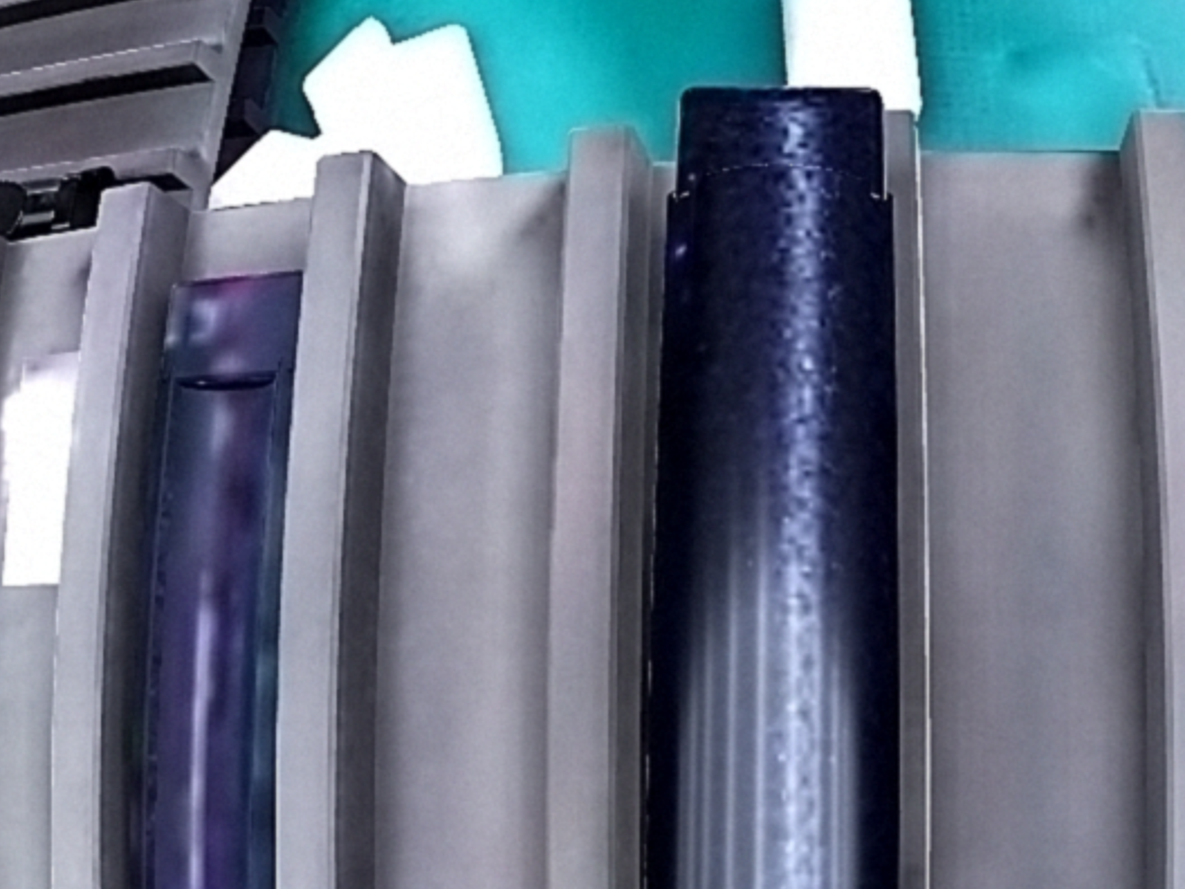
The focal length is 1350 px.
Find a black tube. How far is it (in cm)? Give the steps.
Location: (784, 452)
Endpoints: (646, 777), (899, 780)
Size in the image = sqrt((899 - 646)^2 + (780 - 777)^2) = 253 px
Physical size ≈ 2.2 cm
Depth = focal length * physical size / size in the image = 1350 * 2.2 / 253 = 11.7 cm
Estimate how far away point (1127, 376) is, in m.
0.150
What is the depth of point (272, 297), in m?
0.153
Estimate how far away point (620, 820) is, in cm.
14.2
